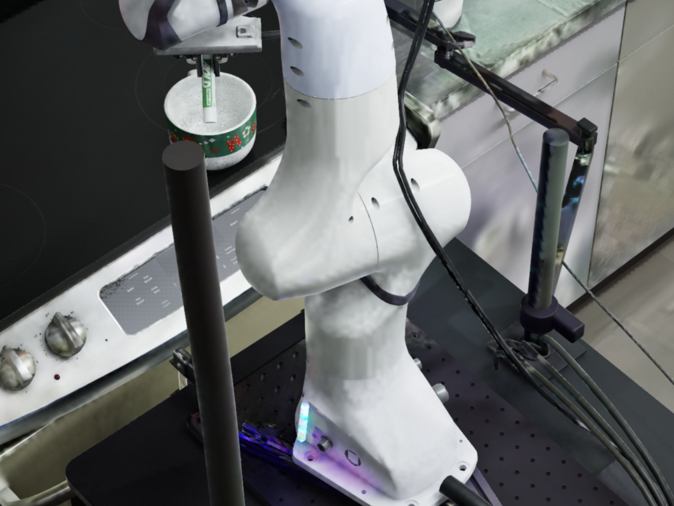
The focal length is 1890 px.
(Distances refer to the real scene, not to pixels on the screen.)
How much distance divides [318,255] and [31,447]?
0.671 m

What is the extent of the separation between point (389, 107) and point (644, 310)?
184.1 cm

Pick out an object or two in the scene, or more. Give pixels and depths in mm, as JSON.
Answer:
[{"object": "green marker", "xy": [210, 106], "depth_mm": 2470}, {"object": "stove knob", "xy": [17, 372], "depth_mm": 2313}]

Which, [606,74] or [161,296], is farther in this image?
[606,74]

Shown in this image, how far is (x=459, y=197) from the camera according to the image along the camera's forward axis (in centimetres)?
195.0

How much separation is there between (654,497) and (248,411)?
19.28 inches

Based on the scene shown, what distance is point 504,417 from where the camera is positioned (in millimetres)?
2246

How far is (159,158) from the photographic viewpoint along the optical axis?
8.407 ft

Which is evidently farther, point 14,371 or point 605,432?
point 14,371

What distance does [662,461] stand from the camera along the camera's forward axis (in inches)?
87.28

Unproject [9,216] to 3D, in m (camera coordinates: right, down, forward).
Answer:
(-0.431, -0.049, 2.494)

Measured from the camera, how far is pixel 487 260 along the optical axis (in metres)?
3.058

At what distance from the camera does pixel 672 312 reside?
3581 millimetres

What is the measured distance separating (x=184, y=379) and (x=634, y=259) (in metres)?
1.555

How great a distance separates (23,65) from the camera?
268.9cm

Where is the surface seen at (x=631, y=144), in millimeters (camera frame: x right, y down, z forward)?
(495, -182, 3179)

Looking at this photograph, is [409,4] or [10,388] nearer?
[10,388]

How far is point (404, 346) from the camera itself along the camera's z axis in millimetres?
2106
